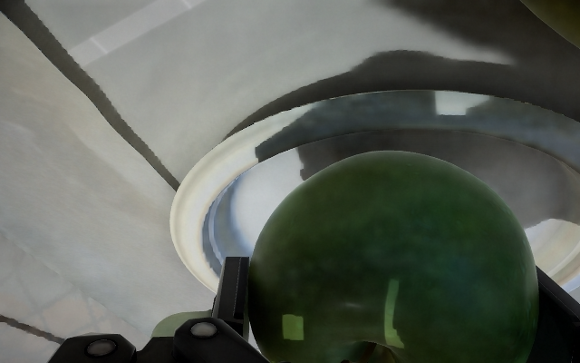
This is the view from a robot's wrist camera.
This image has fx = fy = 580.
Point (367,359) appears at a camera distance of 12.8cm.
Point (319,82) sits 15.5cm from the camera.
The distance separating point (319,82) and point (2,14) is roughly 7.8cm.
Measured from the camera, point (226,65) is 15.2cm away.
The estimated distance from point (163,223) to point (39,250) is 5.8cm.
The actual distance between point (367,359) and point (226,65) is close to 8.1cm.
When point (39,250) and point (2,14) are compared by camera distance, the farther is point (39,250).
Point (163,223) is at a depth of 21.3cm.
